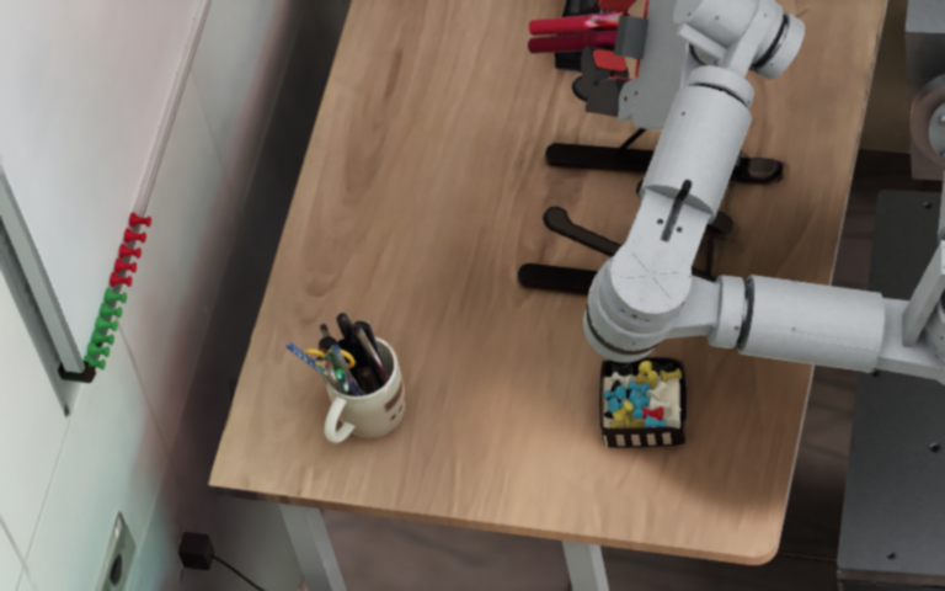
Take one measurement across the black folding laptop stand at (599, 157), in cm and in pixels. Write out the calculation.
Physical size ≈ 10.5 cm
Edge pixels: (552, 166), (646, 150)
Size in the image = √((646 − 552)² + (166 − 150)²) = 95 px
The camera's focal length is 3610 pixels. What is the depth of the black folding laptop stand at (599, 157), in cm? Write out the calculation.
Depth = focal length × physical size ÷ size in the image = 3610 × 10.5 ÷ 95 = 399.0 cm
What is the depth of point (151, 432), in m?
3.910
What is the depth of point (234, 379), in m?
4.194
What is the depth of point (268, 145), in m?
4.227
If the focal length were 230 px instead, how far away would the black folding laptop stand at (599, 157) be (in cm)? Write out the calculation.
Depth = focal length × physical size ÷ size in the image = 230 × 10.5 ÷ 95 = 25.4 cm
